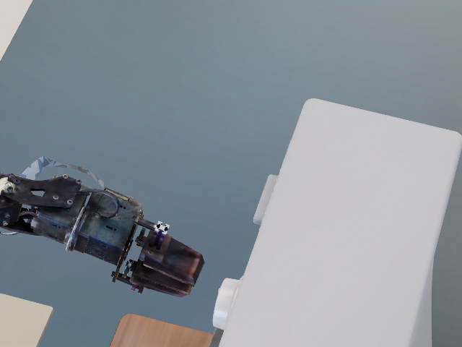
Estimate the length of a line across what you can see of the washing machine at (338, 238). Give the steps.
Real span ≈ 13.4 cm
Edges: (262, 221), (433, 261)
Span in the image = √((433 − 262)² + (261 − 221)²) = 176 px
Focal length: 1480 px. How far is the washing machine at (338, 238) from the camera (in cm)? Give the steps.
Distance from the camera = focal length × real span ÷ span in the image = 1480 × 13.4 ÷ 176 = 112.7 cm
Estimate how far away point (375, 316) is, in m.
1.091
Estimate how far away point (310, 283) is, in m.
1.108
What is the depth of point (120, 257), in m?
1.220
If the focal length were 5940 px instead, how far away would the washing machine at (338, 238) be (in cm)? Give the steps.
Distance from the camera = focal length × real span ÷ span in the image = 5940 × 13.4 ÷ 176 = 452.2 cm
